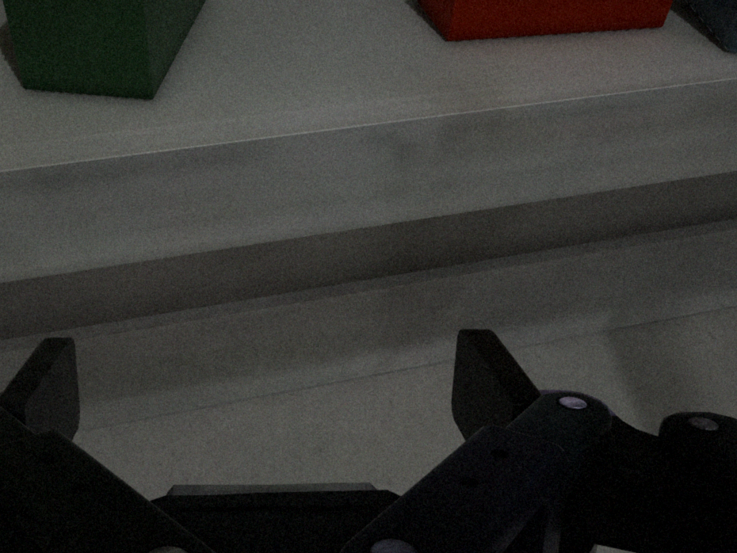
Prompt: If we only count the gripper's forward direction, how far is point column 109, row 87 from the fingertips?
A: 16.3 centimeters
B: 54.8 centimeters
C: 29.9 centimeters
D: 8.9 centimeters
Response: A

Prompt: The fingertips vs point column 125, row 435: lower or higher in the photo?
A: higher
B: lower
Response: A

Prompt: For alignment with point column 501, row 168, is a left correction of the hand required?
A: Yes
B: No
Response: B

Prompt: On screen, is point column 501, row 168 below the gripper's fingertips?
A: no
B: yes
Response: A

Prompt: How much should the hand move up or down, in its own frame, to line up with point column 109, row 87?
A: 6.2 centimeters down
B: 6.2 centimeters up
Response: B

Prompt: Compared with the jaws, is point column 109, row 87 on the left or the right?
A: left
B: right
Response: A

